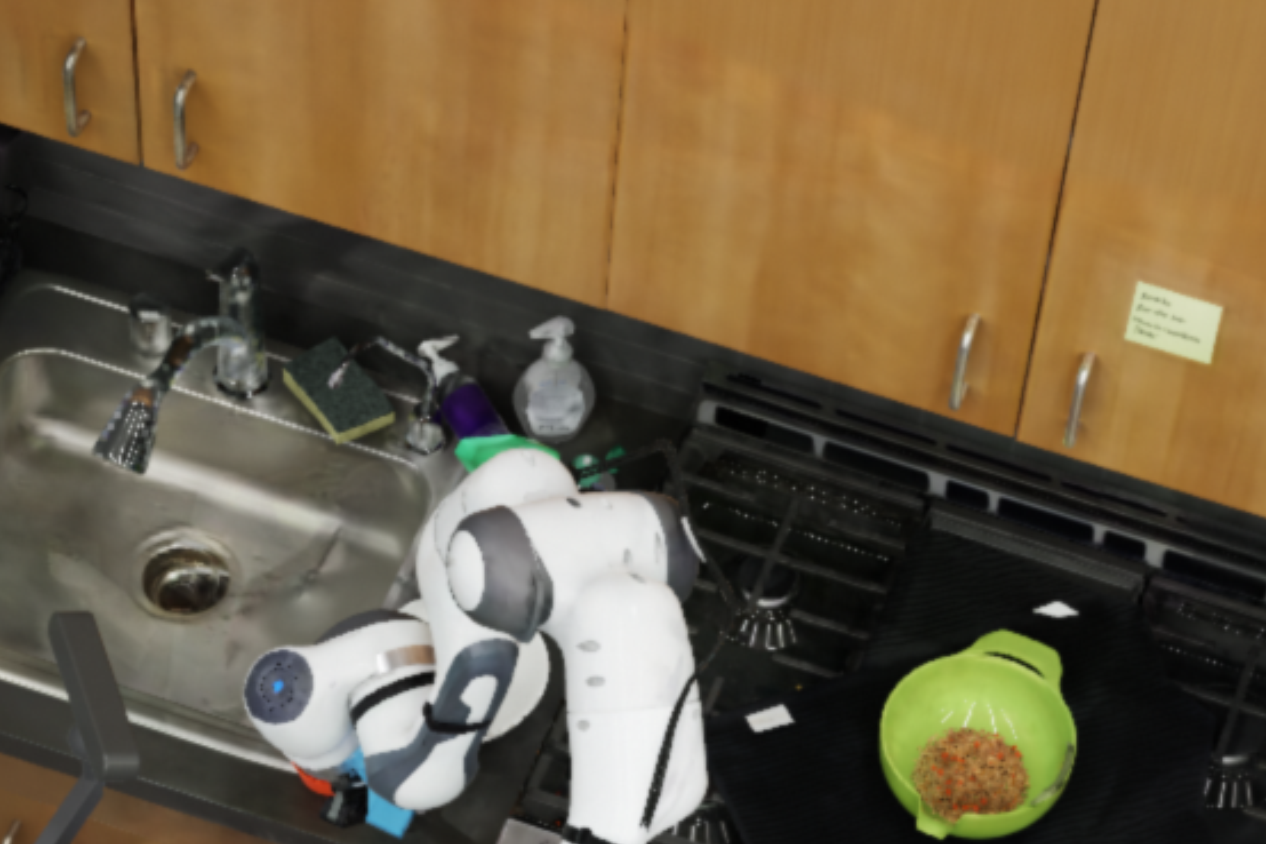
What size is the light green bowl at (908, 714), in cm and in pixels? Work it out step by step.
True span: about 19.2 cm
Edge pixels: (890, 786), (1064, 703)
Apparent span = sqrt((1064 - 890)^2 + (786 - 703)^2) = 193 px
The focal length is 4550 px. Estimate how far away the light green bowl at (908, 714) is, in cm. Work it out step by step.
Distance from the camera = focal length * true span / apparent span = 4550 * 19.2 / 193 = 452.6 cm
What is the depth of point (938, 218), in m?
3.902
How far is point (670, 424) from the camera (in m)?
4.716
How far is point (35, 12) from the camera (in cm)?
407.3
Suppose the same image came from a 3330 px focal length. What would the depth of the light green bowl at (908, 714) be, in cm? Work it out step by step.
Distance from the camera = focal length * true span / apparent span = 3330 * 19.2 / 193 = 331.3 cm
